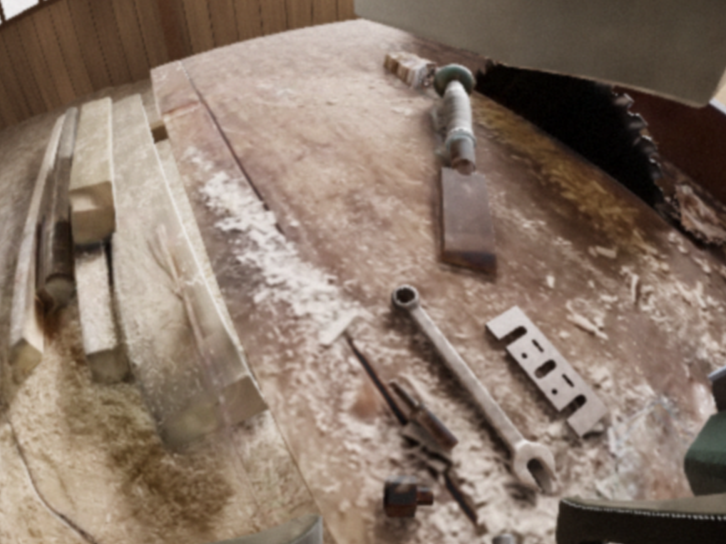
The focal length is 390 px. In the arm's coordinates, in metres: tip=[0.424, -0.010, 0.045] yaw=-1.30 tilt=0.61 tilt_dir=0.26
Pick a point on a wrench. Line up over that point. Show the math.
Wrench: at (490, 407)
Spot straight below the gripper: (413, 541)
Offset right in the picture ≈ 0.040 m
Offset up in the picture ≈ 0.063 m
Picture right, in the arm's axes = (cos(yaw), sin(yaw)) = (cos(-1.30), sin(-1.30)) = (0.267, -0.964)
Picture up, in the arm's axes = (-sin(yaw), cos(yaw)) = (0.964, 0.267)
Move = offset right × picture right + offset up × picture up = 0.040 × (0.267, -0.964) + 0.063 × (0.964, 0.267) = (0.071, -0.022) m
New position = tip + move = (0.424, -0.010) + (0.071, -0.022) = (0.495, -0.032) m
Length of the move = √(0.071² + (-0.022)²) = 0.074 m
Lined up before the move (within 0.02 m)? 0.074 ≥ 0.02, so no
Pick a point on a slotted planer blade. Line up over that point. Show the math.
Slotted planer blade: at (556, 380)
Spot straight below the gripper: (413, 541)
Offset right in the picture ≈ 0.080 m
Offset up in the picture ≈ 0.074 m
Picture right, in the arm's axes = (cos(yaw), sin(yaw)) = (cos(-1.30), sin(-1.30)) = (0.267, -0.964)
Picture up, in the arm's axes = (-sin(yaw), cos(yaw)) = (0.964, 0.267)
Move = offset right × picture right + offset up × picture up = 0.080 × (0.267, -0.964) + 0.074 × (0.964, 0.267) = (0.093, -0.057) m
New position = tip + move = (0.424, -0.010) + (0.093, -0.057) = (0.517, -0.067) m
Length of the move = √(0.093² + (-0.057)²) = 0.109 m
Lined up before the move (within 0.02 m)? 0.109 ≥ 0.02, so no
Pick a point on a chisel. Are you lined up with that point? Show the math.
Chisel: at (460, 184)
Spot straight below the gripper: (413, 541)
Offset right in the picture ≈ 0.047 m
Offset up in the picture ≈ 0.230 m
Picture right, in the arm's axes = (cos(yaw), sin(yaw)) = (cos(-1.30), sin(-1.30)) = (0.267, -0.964)
Picture up, in the arm's axes = (-sin(yaw), cos(yaw)) = (0.964, 0.267)
Move = offset right × picture right + offset up × picture up = 0.047 × (0.267, -0.964) + 0.230 × (0.964, 0.267) = (0.234, 0.016) m
New position = tip + move = (0.424, -0.010) + (0.234, 0.016) = (0.658, 0.006) m
Length of the move = √(0.234² + 0.016²) = 0.235 m
Lined up (within 0.02 m)? 0.235 ≥ 0.02, so no
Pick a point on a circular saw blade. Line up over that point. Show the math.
Circular saw blade: at (524, 91)
Spot straight below the gripper: (413, 541)
Offset right in the picture ≈ 0.145 m
Offset up in the picture ≈ 0.387 m
Picture right, in the arm's axes = (cos(yaw), sin(yaw)) = (cos(-1.30), sin(-1.30)) = (0.267, -0.964)
Picture up, in the arm's axes = (-sin(yaw), cos(yaw)) = (0.964, 0.267)
Move = offset right × picture right + offset up × picture up = 0.145 × (0.267, -0.964) + 0.387 × (0.964, 0.267) = (0.412, -0.036) m
New position = tip + move = (0.424, -0.010) + (0.412, -0.036) = (0.836, -0.046) m
Length of the move = √(0.412² + (-0.036)²) = 0.414 m
Lined up before the move (within 0.02 m)? 0.414 ≥ 0.02, so no
